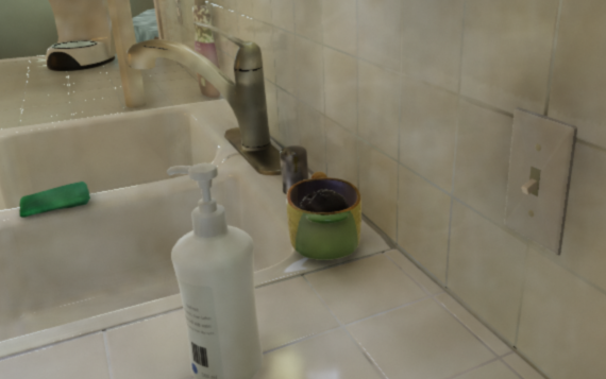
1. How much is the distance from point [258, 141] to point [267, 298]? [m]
My estimate is 0.442m.
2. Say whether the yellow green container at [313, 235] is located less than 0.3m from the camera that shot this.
no
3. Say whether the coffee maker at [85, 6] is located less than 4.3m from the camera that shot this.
yes
